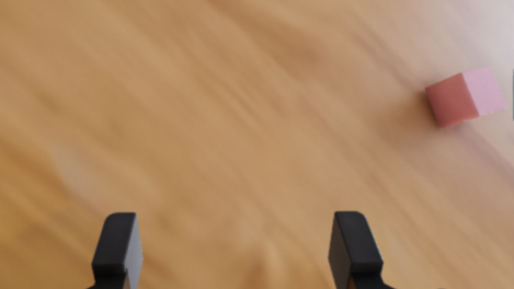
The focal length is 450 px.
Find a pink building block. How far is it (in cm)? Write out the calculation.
Position in the image: (471, 84)
Endpoints: (458, 73), (473, 119)
Span in pixels = √((473 - 458)² + (119 - 73)²) = 48 px
Physical span ≈ 3.0 cm
Depth = focal length · physical span / span in pixels = 450 · 3.0 / 48 = 28.1 cm
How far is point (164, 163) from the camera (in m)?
0.225
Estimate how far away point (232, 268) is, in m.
0.223
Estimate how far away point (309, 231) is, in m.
0.245
